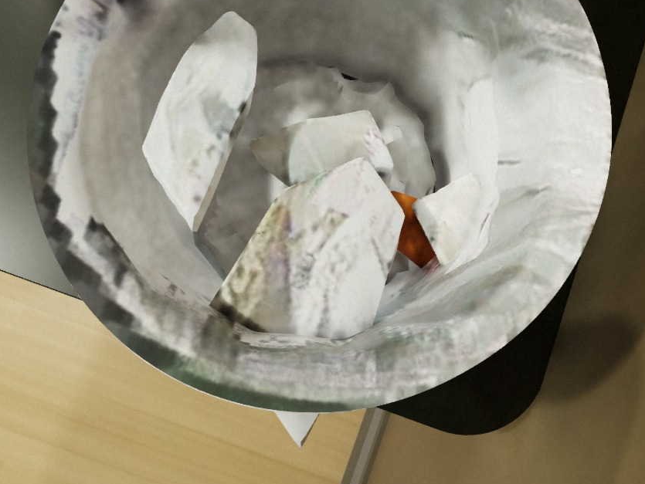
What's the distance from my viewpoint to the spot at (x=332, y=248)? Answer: It's 353 millimeters away.
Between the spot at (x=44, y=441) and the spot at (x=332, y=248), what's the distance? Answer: roughly 1085 millimeters
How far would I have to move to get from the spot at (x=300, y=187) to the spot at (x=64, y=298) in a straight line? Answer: About 1028 millimeters, straight-line.
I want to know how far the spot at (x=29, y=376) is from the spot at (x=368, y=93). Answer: 1049 millimeters or so.
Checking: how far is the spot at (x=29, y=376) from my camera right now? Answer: About 1231 millimeters from the camera.
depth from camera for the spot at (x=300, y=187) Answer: Roughly 359 millimeters.
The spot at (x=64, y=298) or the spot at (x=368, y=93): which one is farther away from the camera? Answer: I'd go with the spot at (x=64, y=298).
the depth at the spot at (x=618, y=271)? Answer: 518 millimeters or so.
